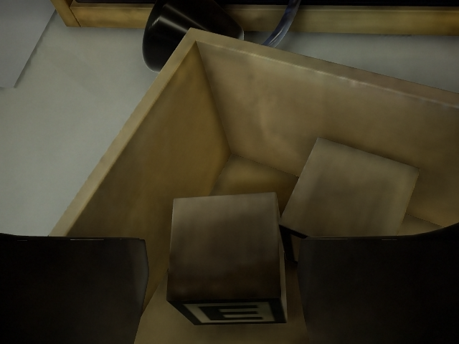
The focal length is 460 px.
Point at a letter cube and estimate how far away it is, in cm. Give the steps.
Pixel: (215, 258)
Edge pixels: (168, 263), (283, 257)
Size in pixels = √((283 − 168)² + (263 − 257)²) = 115 px
True size ≈ 3.0 cm
Distance = focal length × true size ÷ size in pixels = 460 × 3.0 ÷ 115 = 12.0 cm
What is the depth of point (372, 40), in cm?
19.1
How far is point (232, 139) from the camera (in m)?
0.16
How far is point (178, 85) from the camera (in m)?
0.12
